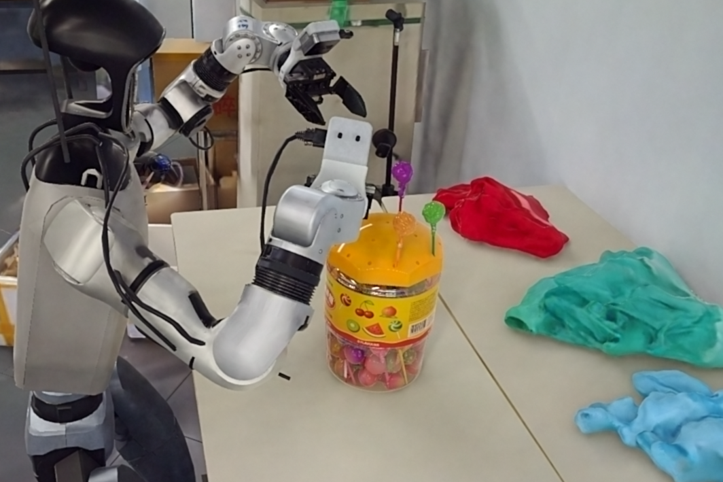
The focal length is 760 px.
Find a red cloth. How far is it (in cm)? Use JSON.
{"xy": [492, 201], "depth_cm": 136.8}
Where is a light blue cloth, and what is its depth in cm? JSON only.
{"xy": [663, 430], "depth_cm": 91.4}
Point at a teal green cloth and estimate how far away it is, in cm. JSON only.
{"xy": [646, 288], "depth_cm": 112.9}
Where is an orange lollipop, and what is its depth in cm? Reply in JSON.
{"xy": [408, 221], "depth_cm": 87.4}
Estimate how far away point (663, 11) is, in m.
1.281
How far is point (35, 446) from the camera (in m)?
0.995
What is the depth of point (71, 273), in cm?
74.4
